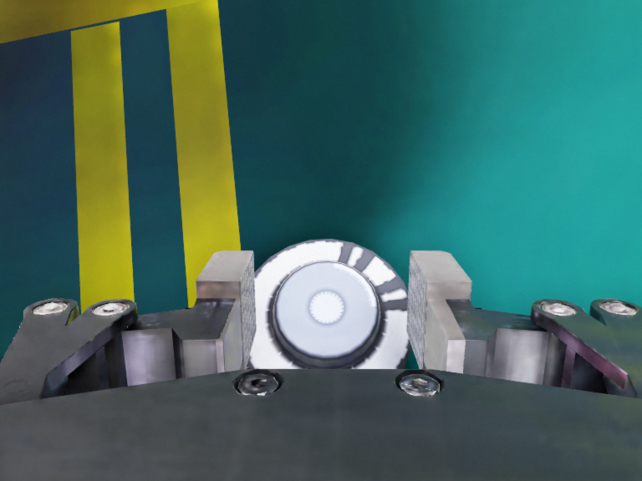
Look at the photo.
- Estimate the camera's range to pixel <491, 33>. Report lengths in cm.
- 13.6 cm from the camera.
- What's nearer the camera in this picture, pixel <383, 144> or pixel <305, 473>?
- I'd say pixel <305, 473>.
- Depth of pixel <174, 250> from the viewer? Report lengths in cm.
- Looks like 14.0 cm.
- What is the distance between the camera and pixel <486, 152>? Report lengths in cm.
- About 13.2 cm.
